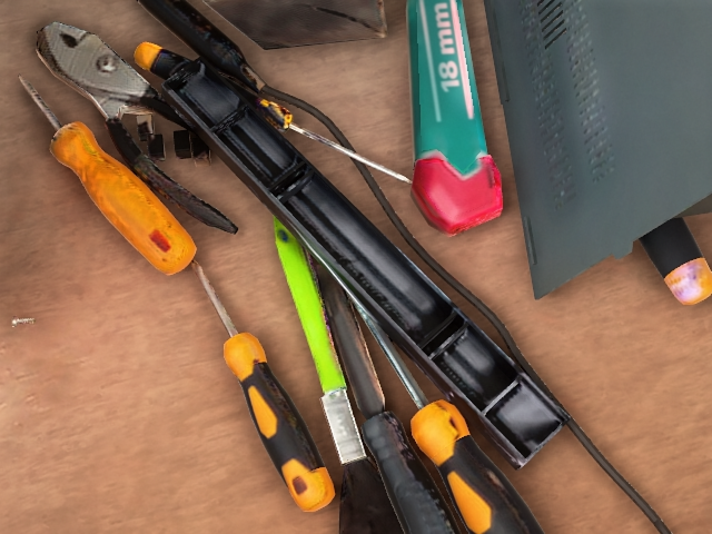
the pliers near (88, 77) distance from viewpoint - 658 mm.
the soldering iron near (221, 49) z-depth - 656 mm.
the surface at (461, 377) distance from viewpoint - 608 mm.
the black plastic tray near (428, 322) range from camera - 616 mm.
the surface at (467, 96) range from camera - 648 mm.
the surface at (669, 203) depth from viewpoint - 547 mm.
